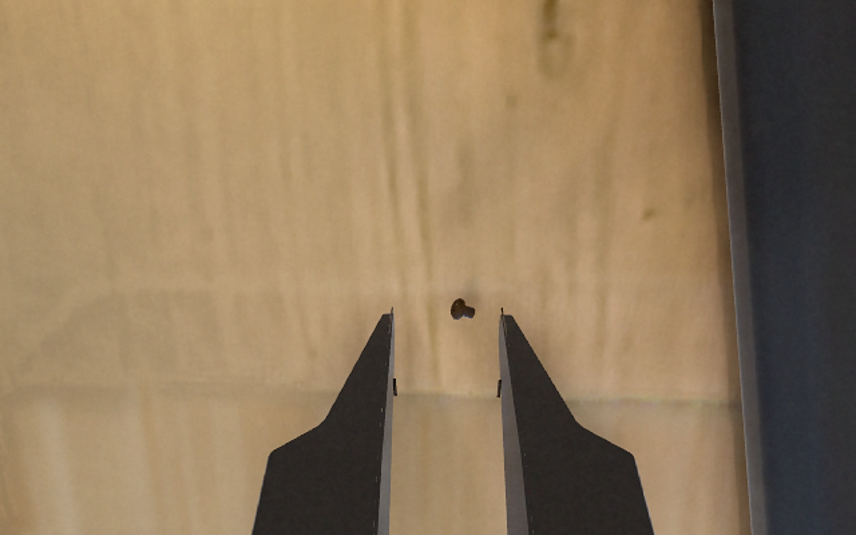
left or right from the jaws to the surface at (369, 225) ... left
range to the surface at (216, 341) from gripper tips ... 0.043 m
remaining stroke from the fingertips to the surface at (417, 46) ... 0.023 m
axial distance tip to the surface at (369, 225) ... 0.015 m
the surface at (417, 46) lateral offset from the fingertips ... left: 0.004 m
